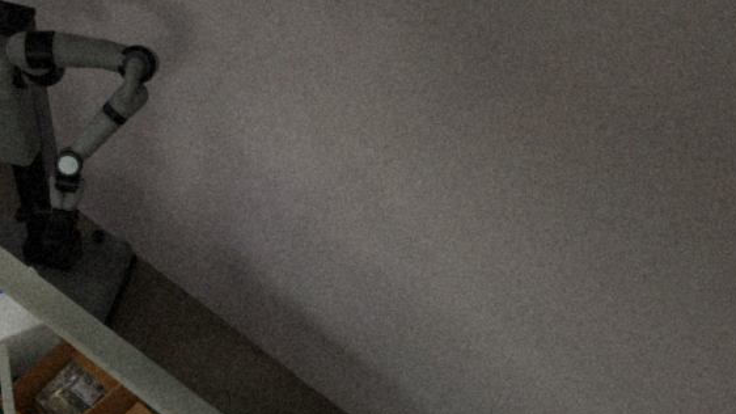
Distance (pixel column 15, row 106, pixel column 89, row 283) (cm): 91
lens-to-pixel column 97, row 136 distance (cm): 217
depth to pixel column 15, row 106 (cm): 232
